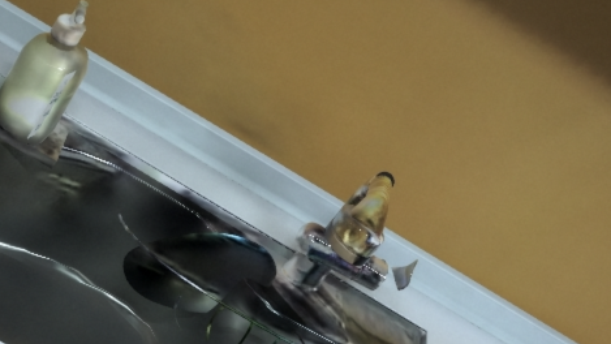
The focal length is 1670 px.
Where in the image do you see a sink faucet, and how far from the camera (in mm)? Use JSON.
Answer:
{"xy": [310, 263], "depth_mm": 2155}

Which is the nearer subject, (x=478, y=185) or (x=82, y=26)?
(x=82, y=26)

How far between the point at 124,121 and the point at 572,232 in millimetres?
623

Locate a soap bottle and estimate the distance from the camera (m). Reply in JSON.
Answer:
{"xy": [55, 72], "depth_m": 1.998}

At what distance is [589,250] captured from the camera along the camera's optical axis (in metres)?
2.29

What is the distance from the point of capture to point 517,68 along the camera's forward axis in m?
2.16

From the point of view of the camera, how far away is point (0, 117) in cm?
204.6

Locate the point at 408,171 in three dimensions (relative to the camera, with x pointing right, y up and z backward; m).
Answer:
(0.138, 0.001, -2.248)

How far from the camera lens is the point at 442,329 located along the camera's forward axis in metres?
2.27

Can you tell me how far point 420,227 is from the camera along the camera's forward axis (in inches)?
90.21

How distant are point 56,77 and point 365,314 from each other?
1.742 ft

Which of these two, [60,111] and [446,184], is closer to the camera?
[60,111]

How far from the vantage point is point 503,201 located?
2.26 meters

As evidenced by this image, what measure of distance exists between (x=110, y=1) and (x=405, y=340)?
592 mm

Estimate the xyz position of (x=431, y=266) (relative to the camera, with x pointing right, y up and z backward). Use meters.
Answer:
(0.173, -0.129, -2.292)

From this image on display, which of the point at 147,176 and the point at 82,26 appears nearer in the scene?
the point at 82,26

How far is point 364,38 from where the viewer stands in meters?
2.15

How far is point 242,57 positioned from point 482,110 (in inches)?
12.59

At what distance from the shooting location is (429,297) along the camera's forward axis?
2314 millimetres
